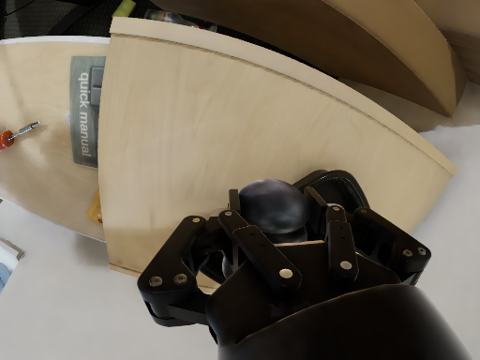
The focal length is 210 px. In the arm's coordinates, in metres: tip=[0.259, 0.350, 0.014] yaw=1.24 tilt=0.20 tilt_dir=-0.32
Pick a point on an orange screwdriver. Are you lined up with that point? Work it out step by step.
Orange screwdriver: pixel (7, 136)
Going straight down, the gripper lands at: (260, 159)
Gap right in the image ≈ -0.409 m
Gap up in the image ≈ 0.057 m
Image right, in the arm's axes = (cos(yaw), sin(yaw)) = (cos(1.24), sin(1.24)) = (0.325, 0.946)
Image up, in the arm's axes = (-sin(yaw), cos(yaw)) = (-0.946, 0.325)
Move = gap right * image right + gap up * image up = -0.409 * (0.325, 0.946) + 0.057 * (-0.946, 0.325) = (-0.187, -0.368) m
Goal = tip + move = (0.259, 0.350) + (-0.187, -0.368) = (0.072, -0.018) m
Distance to move = sqrt((-0.187)^2 + (-0.368)^2) = 0.413 m
Lined up (within 0.02 m)? 0.413 >= 0.02, so no
